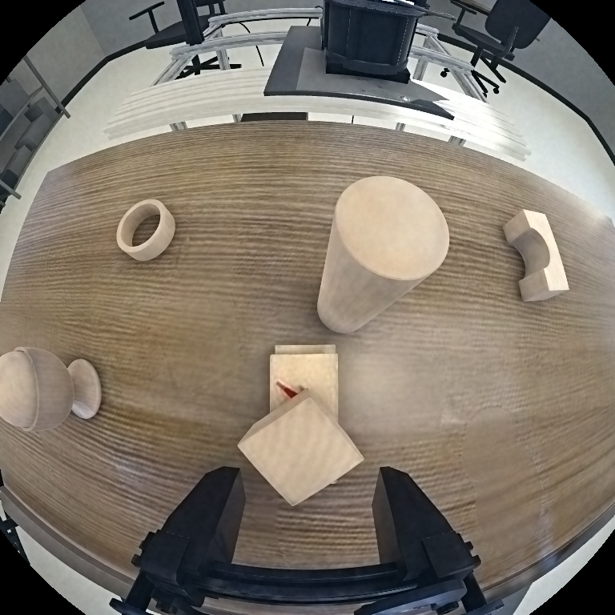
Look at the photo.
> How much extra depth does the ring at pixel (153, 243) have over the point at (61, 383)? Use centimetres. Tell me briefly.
Estimated 4.6 cm.
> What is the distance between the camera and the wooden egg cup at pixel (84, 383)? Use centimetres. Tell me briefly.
It's 12.4 cm away.
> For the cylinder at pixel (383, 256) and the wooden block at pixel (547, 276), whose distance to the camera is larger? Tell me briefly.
That's the wooden block.
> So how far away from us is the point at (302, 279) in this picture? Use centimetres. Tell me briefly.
Approximately 15.0 cm.
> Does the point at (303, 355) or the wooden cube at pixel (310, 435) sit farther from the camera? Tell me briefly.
The point at (303, 355) is more distant.
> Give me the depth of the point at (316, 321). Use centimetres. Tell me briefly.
Estimated at 14.4 cm.
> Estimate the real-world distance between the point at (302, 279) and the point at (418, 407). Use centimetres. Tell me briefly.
It comes to 10.1 cm.
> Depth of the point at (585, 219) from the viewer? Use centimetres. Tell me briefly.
That's 17.2 cm.
